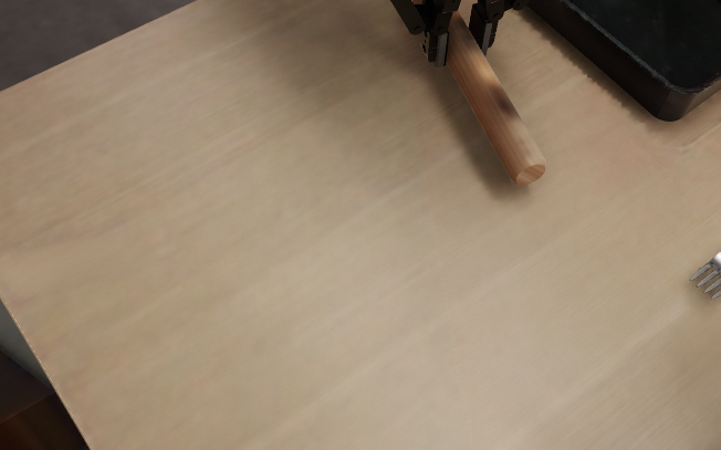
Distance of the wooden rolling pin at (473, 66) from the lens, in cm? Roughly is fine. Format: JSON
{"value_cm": 64}
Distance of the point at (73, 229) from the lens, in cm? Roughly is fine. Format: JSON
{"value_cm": 61}
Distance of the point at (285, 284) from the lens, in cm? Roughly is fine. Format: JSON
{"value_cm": 59}
